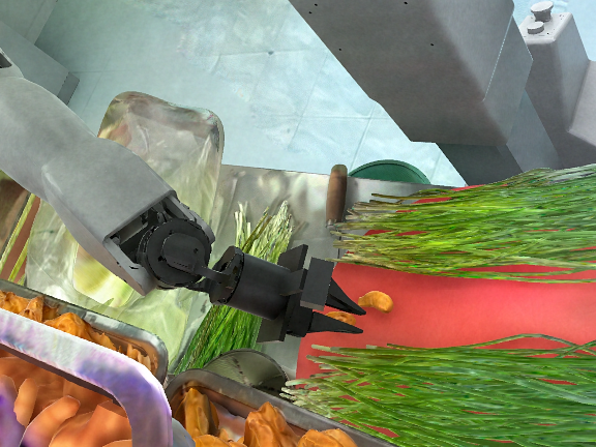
Pixel (467,51) to the green onion handful at (420,261), how far (millimetres)? Answer: 269 mm
Pixel (48,135) to pixel (566,69), how far (millimetres)? Answer: 950 mm
Pixel (537,139) to pixel (97,400), how far (millimetres)? Answer: 970 mm
